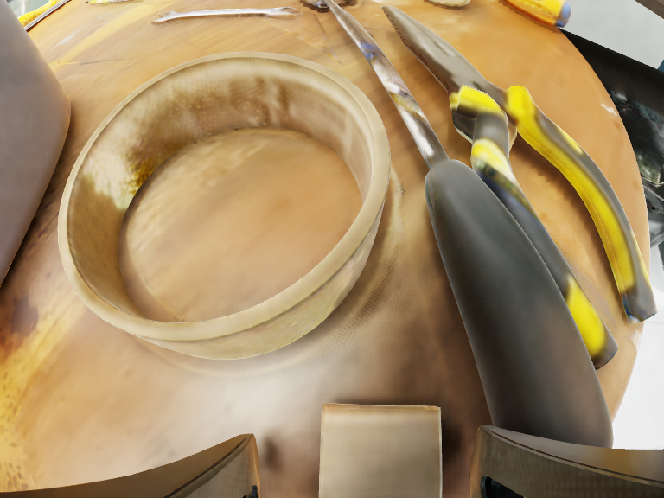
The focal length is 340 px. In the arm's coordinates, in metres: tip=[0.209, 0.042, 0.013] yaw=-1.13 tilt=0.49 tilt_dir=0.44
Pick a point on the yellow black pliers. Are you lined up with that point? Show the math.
Yellow black pliers: pixel (481, 108)
Spot straight below the gripper: (362, 454)
Gap right in the picture ≈ 0.041 m
Gap up in the picture ≈ 0.098 m
Picture right, in the arm's axes = (cos(yaw), sin(yaw)) = (cos(-1.13), sin(-1.13)) = (0.427, -0.904)
Picture up, in the arm's axes = (-sin(yaw), cos(yaw)) = (0.904, 0.427)
Move = gap right × picture right + gap up × picture up = 0.041 × (0.427, -0.904) + 0.098 × (0.904, 0.427) = (0.106, 0.005) m
Target = tip + move = (0.209, 0.042) + (0.106, 0.005) = (0.315, 0.047) m
Length of the move = √(0.106² + 0.005²) = 0.106 m
Lined up (within 0.02 m)? 0.106 ≥ 0.02, so no
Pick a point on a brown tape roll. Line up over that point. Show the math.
Brown tape roll: pixel (128, 147)
Spot straight below the gripper: (362, 454)
Gap right in the picture ≈ -0.074 m
Gap up in the picture ≈ 0.085 m
Picture right, in the arm's axes = (cos(yaw), sin(yaw)) = (cos(-1.13), sin(-1.13)) = (0.427, -0.904)
Picture up, in the arm's axes = (-sin(yaw), cos(yaw)) = (0.904, 0.427)
Move = gap right × picture right + gap up × picture up = -0.074 × (0.427, -0.904) + 0.085 × (0.904, 0.427) = (0.045, 0.103) m
Target = tip + move = (0.209, 0.042) + (0.045, 0.103) = (0.254, 0.145) m
Length of the move = √(0.045² + 0.103²) = 0.112 m
Lined up already (within 0.02 m)? 0.112 ≥ 0.02, so no
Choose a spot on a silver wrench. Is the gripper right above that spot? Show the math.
Silver wrench: pixel (166, 18)
Spot straight below the gripper: (362, 454)
Gap right in the picture ≈ -0.110 m
Gap up in the picture ≈ 0.214 m
Picture right, in the arm's axes = (cos(yaw), sin(yaw)) = (cos(-1.13), sin(-1.13)) = (0.427, -0.904)
Picture up, in the arm's axes = (-sin(yaw), cos(yaw)) = (0.904, 0.427)
Move = gap right × picture right + gap up × picture up = -0.110 × (0.427, -0.904) + 0.214 × (0.904, 0.427) = (0.146, 0.191) m
Target = tip + move = (0.209, 0.042) + (0.146, 0.191) = (0.355, 0.233) m
Length of the move = √(0.146² + 0.191²) = 0.240 m
Lined up (within 0.02 m)? 0.240 ≥ 0.02, so no
